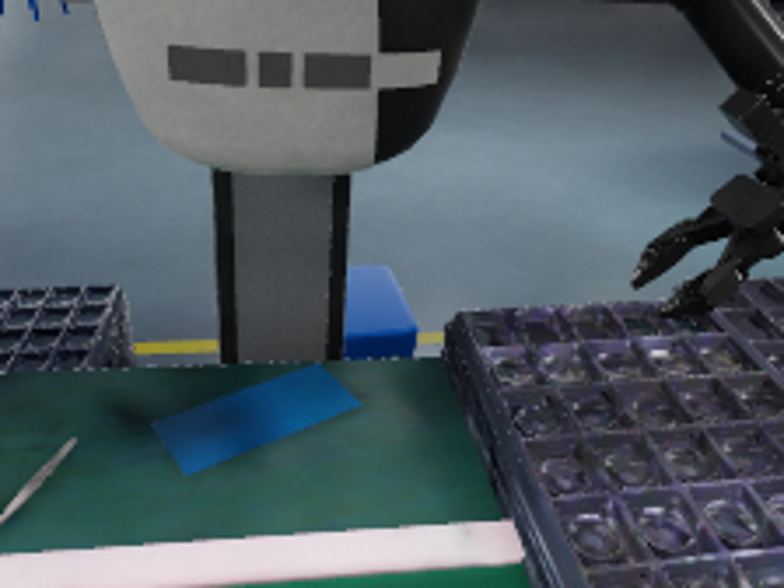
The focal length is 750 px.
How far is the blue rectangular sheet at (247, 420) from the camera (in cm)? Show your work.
True size ≈ 18.6 cm
Edges: (168, 449), (342, 386)
Size in the image = sqrt((342 - 168)^2 + (449 - 386)^2) = 185 px
Depth = focal length * true size / size in the image = 750 * 18.6 / 185 = 75.4 cm
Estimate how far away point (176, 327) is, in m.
2.14
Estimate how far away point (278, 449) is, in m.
0.71
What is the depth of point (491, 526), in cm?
64.2
